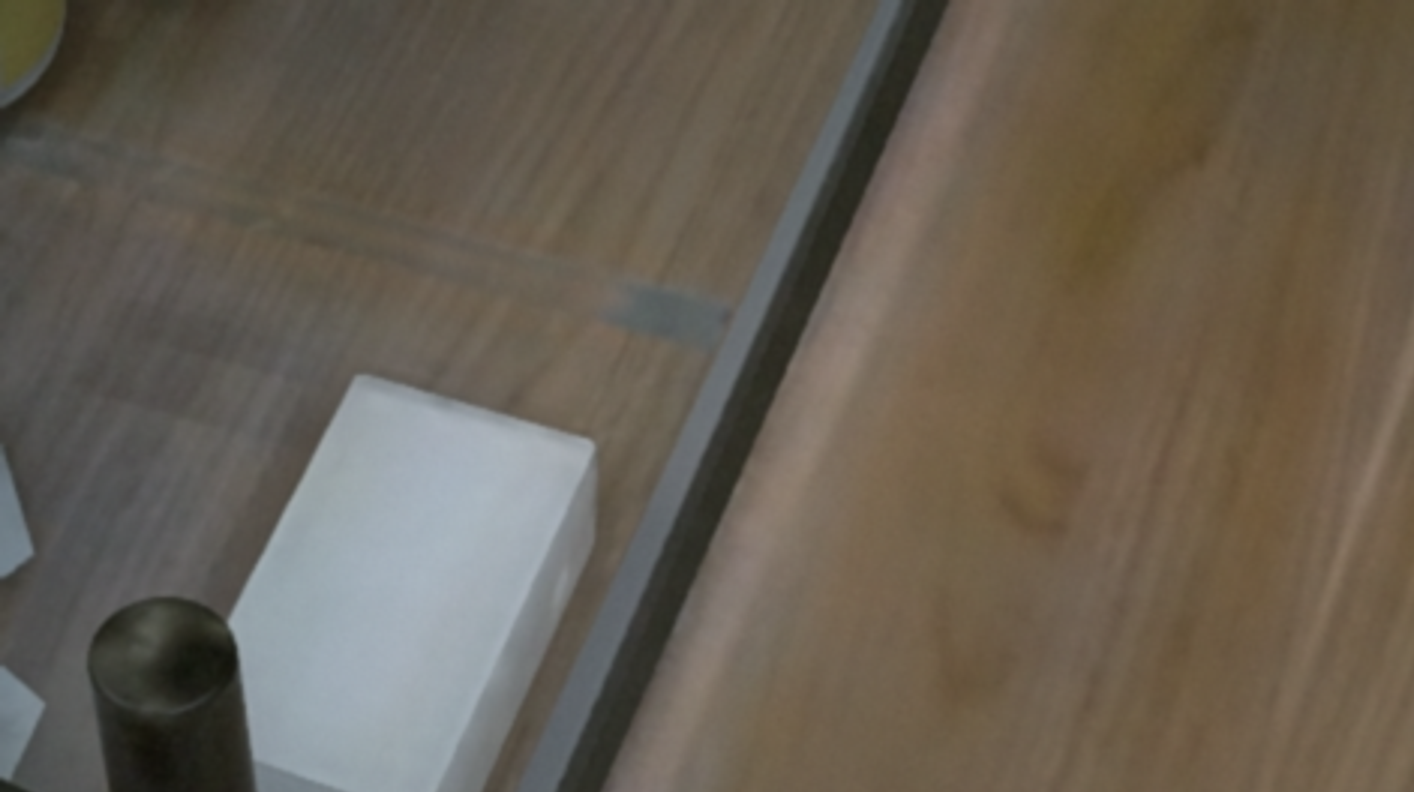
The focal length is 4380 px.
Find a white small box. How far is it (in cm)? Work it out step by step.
Location: (427, 610)
Endpoints: (255, 564), (528, 688)
Span in pixels = sqrt((528 - 255)**2 + (688 - 564)**2) = 300 px
Real span ~ 8.6 cm
Depth = focal length * real span / span in pixels = 4380 * 8.6 / 300 = 125.6 cm
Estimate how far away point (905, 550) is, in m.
1.25
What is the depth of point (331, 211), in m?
1.37
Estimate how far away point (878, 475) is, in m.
1.27
